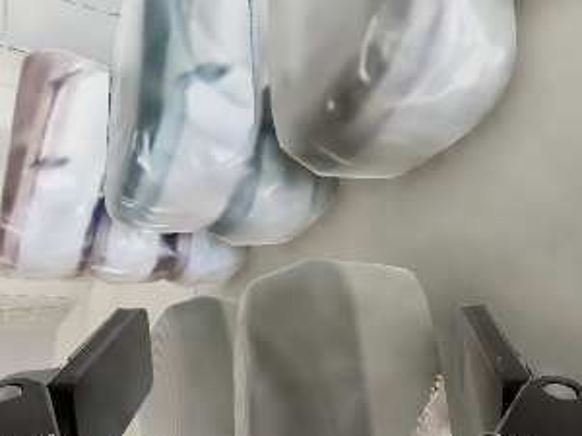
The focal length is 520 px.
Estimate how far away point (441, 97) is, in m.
0.145
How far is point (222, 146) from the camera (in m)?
0.204
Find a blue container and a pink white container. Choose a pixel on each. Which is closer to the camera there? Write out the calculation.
Blue container: at (187, 80), depth ≈ 20.1 cm
Pink white container: at (55, 86), depth ≈ 28.1 cm
Comparison: 20.1 < 28.1
Closer: blue container
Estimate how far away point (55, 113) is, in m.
0.274
